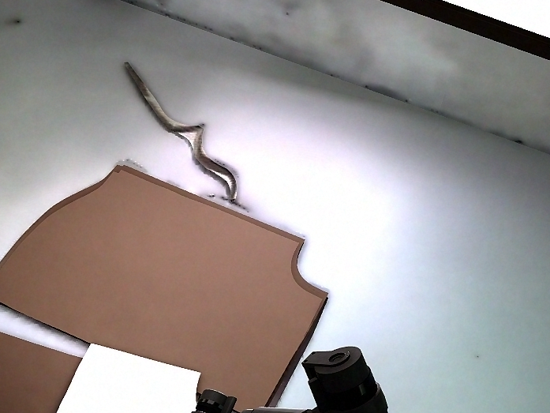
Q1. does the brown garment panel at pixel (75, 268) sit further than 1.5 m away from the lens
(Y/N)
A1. Y.

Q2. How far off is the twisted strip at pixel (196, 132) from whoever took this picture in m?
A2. 2.50

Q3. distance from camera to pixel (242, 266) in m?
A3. 2.31

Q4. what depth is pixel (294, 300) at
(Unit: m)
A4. 2.27

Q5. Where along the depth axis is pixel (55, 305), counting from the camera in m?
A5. 2.23

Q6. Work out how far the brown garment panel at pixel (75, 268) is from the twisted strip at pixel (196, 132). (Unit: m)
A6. 0.40

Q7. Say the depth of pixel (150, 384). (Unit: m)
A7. 2.13

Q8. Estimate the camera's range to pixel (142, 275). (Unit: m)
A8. 2.28

